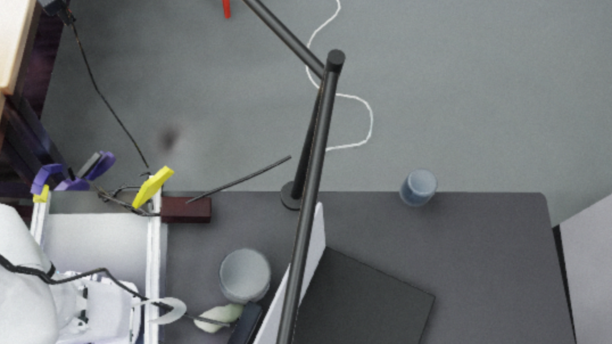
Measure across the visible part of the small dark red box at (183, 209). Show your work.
Actual size ≈ 10.8 cm
Edges: (160, 209), (211, 209)
Apparent size = 211 - 160 = 51 px
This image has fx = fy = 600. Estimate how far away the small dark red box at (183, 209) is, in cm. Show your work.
Depth = focal length · actual size / apparent size = 600 · 10.8 / 51 = 127.1 cm
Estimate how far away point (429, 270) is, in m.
1.298
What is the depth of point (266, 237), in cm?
131.9
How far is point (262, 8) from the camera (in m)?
0.918
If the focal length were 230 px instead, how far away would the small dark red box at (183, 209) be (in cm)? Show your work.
Depth = focal length · actual size / apparent size = 230 · 10.8 / 51 = 48.7 cm
